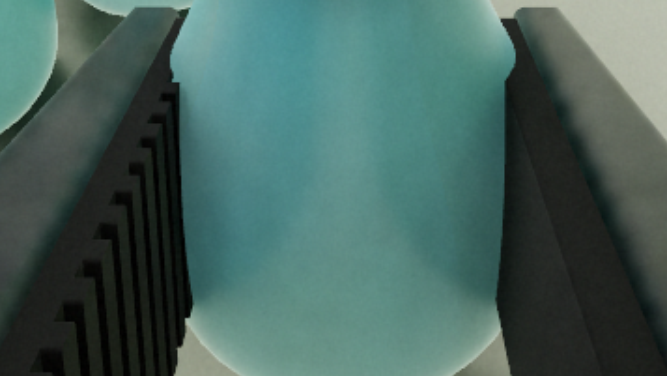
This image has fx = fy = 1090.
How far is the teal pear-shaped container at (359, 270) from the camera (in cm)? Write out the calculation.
Physical span ~ 2.5 cm
Edges: (179, 90), (504, 109)
Span in pixels = sqrt((504 - 179)**2 + (109 - 90)**2) = 326 px
Distance from the camera = focal length * physical span / span in pixels = 1090 * 2.5 / 326 = 8.4 cm
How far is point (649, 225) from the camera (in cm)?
6.2
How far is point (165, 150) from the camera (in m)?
0.081
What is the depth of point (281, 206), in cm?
8.2
